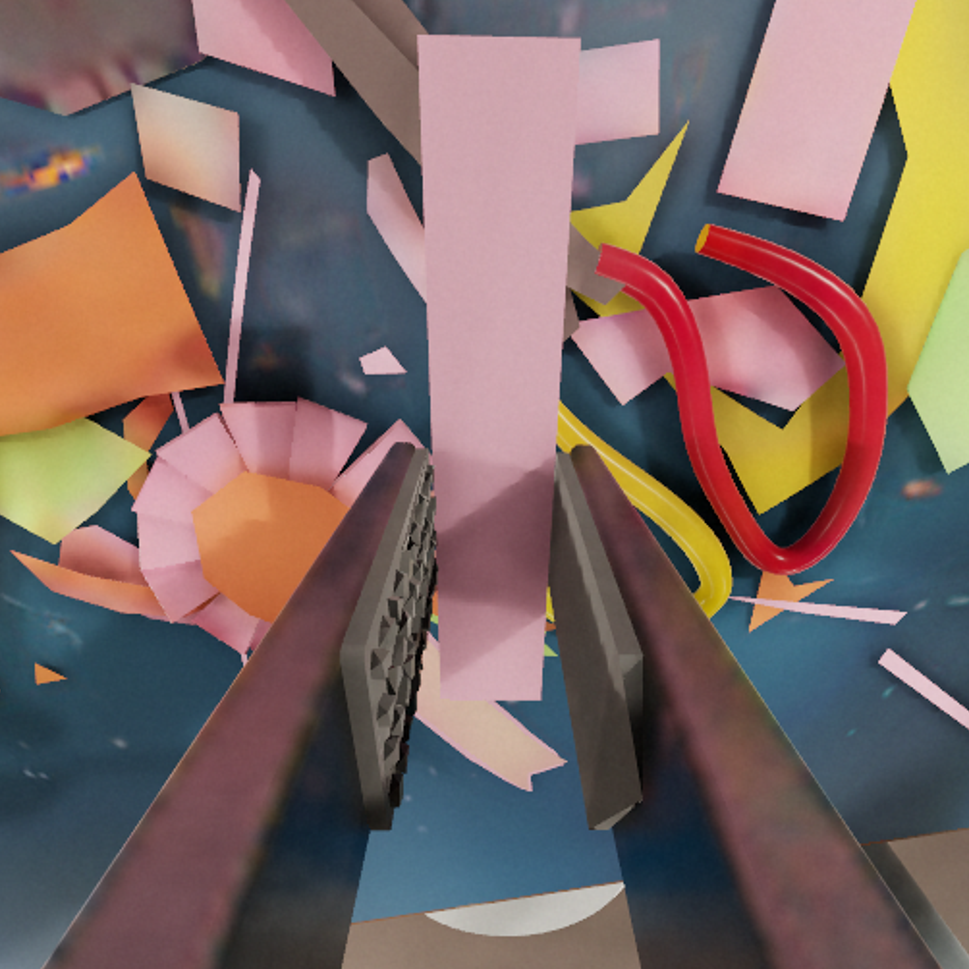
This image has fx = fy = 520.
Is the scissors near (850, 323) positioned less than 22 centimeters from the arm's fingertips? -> yes
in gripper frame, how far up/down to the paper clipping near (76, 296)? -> 3.1 centimeters up
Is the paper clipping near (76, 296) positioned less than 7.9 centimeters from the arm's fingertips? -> no
